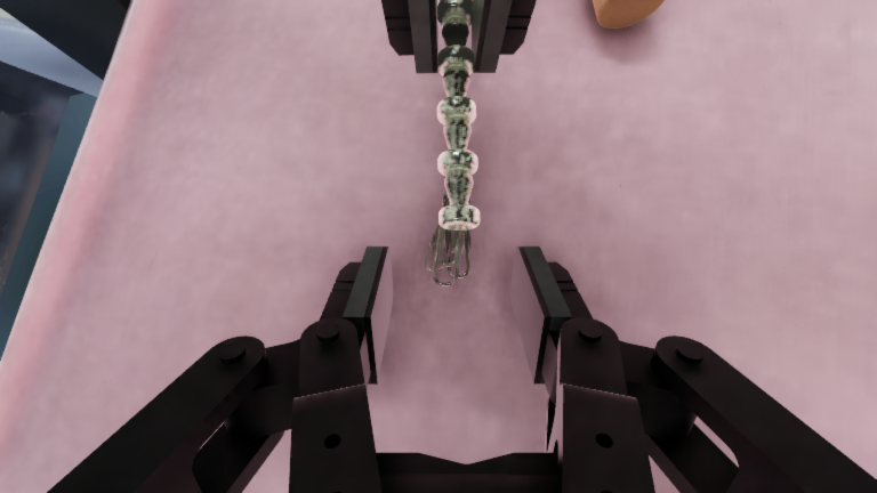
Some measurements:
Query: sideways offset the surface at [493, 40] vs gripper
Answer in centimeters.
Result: Right by 1.0 cm
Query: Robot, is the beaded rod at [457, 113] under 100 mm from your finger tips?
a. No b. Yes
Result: b
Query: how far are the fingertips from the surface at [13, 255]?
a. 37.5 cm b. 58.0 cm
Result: a
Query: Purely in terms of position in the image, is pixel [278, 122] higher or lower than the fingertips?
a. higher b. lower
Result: a
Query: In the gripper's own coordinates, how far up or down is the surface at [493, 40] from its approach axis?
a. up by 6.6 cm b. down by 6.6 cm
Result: a
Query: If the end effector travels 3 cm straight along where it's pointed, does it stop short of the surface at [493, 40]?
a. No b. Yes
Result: a
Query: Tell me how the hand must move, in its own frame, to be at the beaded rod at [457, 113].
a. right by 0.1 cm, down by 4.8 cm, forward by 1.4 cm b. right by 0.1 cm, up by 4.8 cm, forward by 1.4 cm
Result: b
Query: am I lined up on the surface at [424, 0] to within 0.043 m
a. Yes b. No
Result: b
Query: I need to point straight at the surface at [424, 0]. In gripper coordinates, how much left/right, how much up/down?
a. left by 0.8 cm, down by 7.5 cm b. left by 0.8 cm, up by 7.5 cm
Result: b
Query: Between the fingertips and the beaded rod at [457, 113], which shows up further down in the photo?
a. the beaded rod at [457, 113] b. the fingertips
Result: b
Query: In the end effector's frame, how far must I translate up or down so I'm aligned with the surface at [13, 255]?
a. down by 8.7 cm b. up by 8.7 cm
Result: a
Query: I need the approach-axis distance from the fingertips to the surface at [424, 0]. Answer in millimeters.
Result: 7 mm
